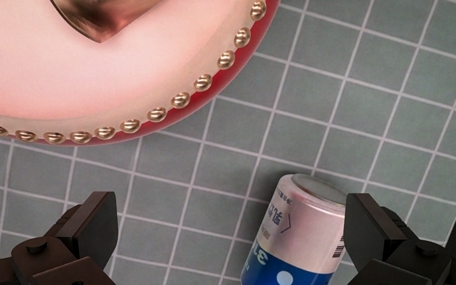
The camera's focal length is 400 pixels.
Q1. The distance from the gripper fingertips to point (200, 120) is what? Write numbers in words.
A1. Seventeen centimetres.

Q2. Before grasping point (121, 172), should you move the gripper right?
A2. No.

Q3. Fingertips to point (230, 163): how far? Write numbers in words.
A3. Eighteen centimetres.

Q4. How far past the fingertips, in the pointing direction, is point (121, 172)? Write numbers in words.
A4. Sixteen centimetres.

